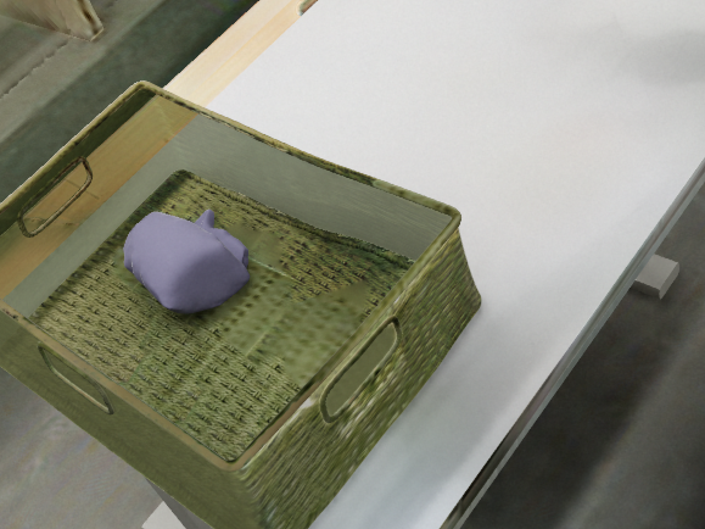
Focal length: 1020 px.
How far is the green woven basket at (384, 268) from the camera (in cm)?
82.3
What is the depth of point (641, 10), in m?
1.027
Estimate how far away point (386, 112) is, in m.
1.024
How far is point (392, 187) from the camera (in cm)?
77.8
